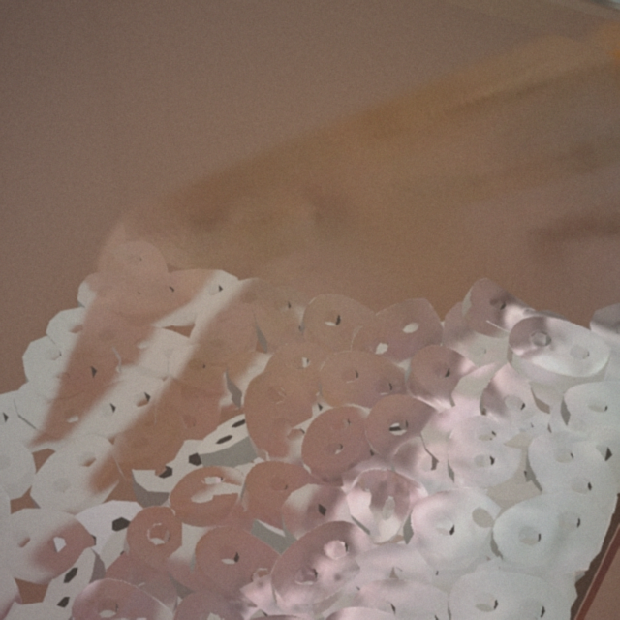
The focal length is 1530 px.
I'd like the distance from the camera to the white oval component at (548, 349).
328 millimetres
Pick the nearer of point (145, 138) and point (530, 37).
point (530, 37)
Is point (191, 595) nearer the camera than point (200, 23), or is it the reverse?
point (191, 595)
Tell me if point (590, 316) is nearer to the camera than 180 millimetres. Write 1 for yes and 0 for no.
0
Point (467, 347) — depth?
350 millimetres
